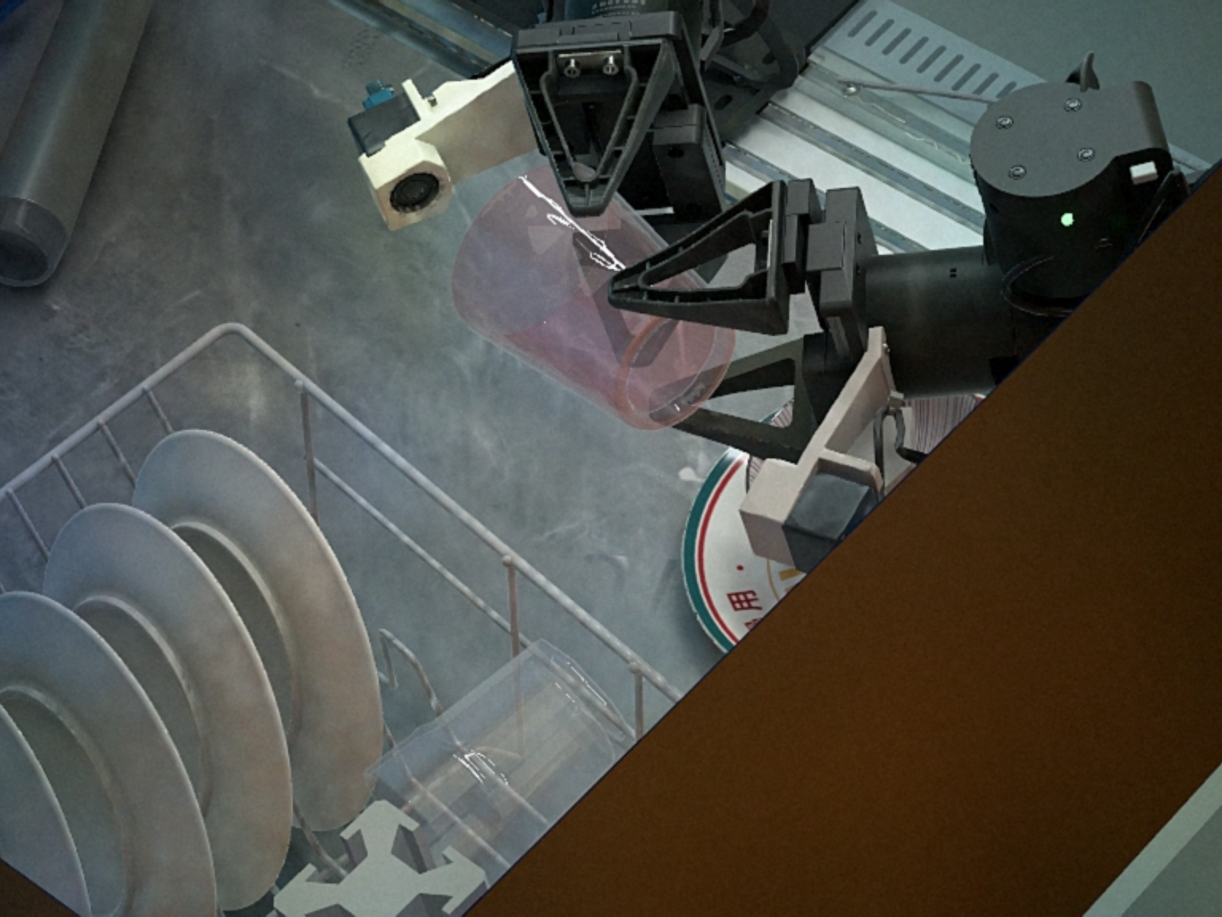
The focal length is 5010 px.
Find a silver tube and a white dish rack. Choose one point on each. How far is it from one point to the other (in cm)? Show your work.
Silver tube: pixel (66, 115), depth ≈ 240.9 cm
White dish rack: pixel (677, 694), depth ≈ 201.7 cm
Offset across the image ≈ 39.0 cm
Depth offset = 240.9 - 201.7 = 39.2 cm
Straight-line distance = sqrt(offset across the image^2 + depth offset^2) = sqrt(39.0^2 + 39.2^2) = 55.3 cm
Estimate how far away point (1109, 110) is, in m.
1.85
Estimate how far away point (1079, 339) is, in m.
1.00
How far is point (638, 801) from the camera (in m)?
0.95
